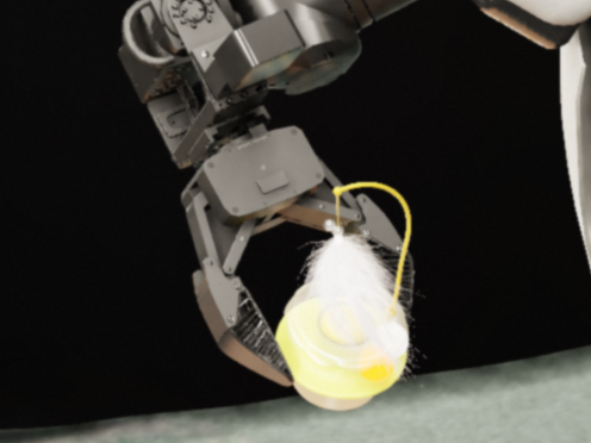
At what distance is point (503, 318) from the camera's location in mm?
3691

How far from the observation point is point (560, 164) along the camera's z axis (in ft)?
11.74

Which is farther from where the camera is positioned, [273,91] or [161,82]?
[273,91]

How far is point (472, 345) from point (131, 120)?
448 millimetres

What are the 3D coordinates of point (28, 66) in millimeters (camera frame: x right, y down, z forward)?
(-252, -147, 3474)

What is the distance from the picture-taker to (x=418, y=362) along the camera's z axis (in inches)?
146.60

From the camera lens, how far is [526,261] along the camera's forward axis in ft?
11.97

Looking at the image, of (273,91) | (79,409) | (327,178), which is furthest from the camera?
(79,409)

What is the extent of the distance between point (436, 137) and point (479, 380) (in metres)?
0.35

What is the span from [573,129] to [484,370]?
5.905 ft

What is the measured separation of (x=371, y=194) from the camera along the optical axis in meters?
3.58

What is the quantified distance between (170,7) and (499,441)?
1334 mm

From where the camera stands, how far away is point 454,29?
3458mm

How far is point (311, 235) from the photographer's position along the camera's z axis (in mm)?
3611

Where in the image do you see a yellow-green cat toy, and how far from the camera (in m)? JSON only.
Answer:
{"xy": [337, 316], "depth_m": 2.335}

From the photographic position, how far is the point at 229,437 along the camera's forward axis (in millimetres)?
3775

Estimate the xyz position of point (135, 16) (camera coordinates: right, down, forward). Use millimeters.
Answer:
(-108, -138, 2481)
